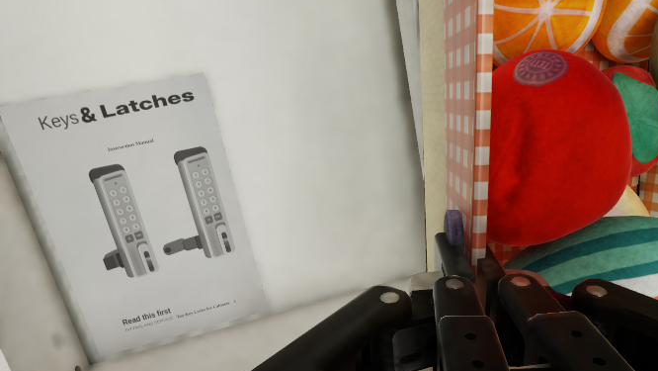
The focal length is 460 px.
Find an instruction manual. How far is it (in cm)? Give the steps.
Location: (121, 223)
Endpoints: (101, 90), (169, 337)
Size in the image = √((169 - 101)² + (337 - 90)²) = 256 px
Physical size ≈ 21.3 cm
Distance = focal length × physical size / size in the image = 460 × 21.3 / 256 = 38.3 cm
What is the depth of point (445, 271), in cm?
14.3
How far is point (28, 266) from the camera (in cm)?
34.6
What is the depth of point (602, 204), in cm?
17.4
